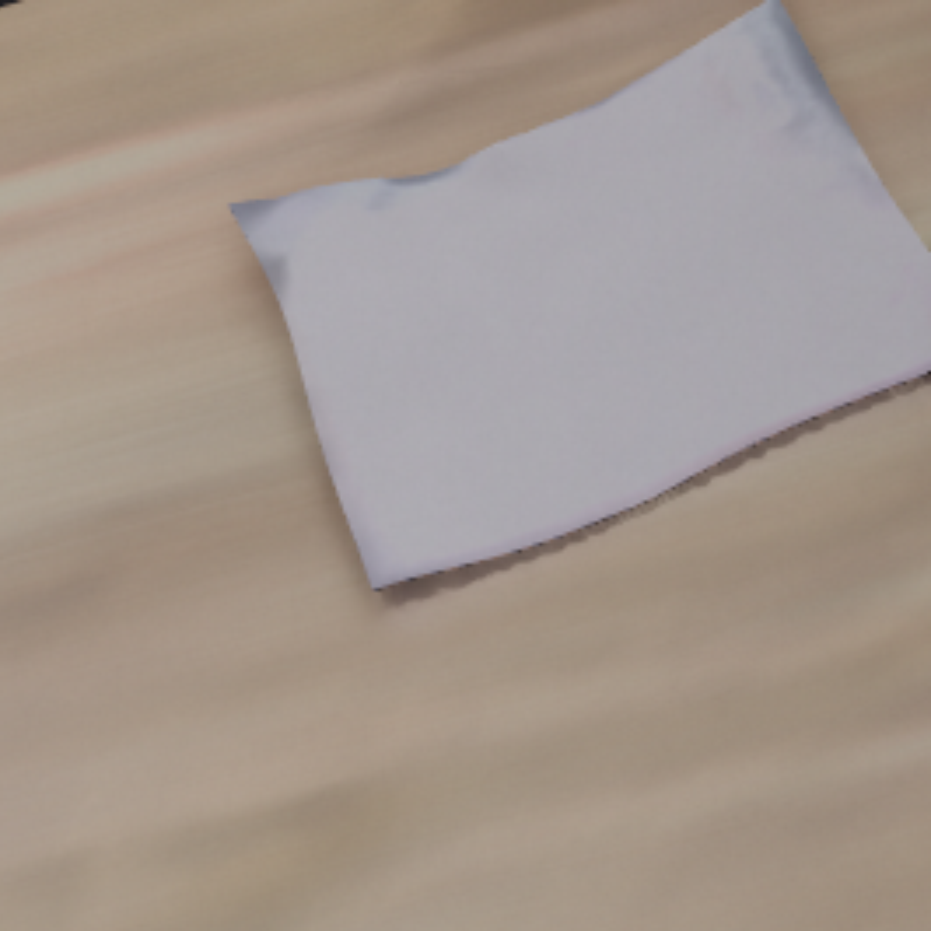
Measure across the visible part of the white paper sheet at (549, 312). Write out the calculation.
Actual size ≈ 16.0 cm
Opposite edges: (308, 403), (884, 186)
Apparent size = √((884 - 308)² + (403 - 186)²) = 616 px
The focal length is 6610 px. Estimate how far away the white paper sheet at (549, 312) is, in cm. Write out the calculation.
Distance from the camera = focal length × actual size / apparent size = 6610 × 16.0 / 616 = 171.7 cm
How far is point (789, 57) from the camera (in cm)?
176.8
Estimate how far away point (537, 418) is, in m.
1.708
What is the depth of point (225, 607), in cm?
171.0
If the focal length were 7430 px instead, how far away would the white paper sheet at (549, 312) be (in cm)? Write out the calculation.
Distance from the camera = focal length × actual size / apparent size = 7430 × 16.0 / 616 = 193.0 cm
